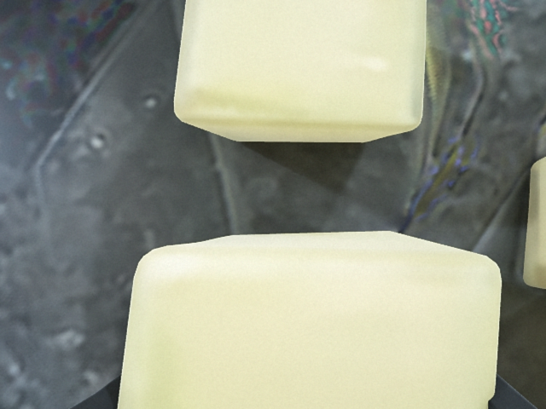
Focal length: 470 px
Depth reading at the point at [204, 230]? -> 20.3 centimetres
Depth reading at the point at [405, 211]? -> 20.6 centimetres
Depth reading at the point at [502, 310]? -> 20.3 centimetres
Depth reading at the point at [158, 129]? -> 20.7 centimetres
